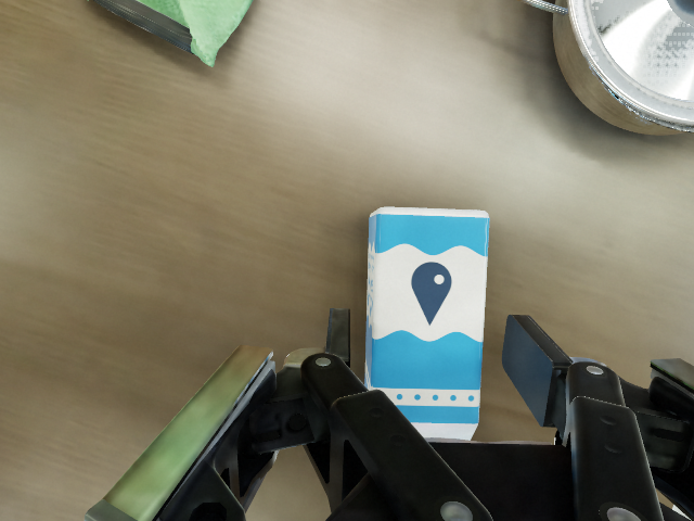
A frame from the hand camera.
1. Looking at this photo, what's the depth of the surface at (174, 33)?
Roughly 17.0 cm.
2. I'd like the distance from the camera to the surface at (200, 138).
Roughly 19.0 cm.
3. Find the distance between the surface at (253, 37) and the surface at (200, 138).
Roughly 4.8 cm.
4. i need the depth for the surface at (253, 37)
Roughly 18.8 cm.
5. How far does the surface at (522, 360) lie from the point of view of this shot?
Roughly 14.9 cm.
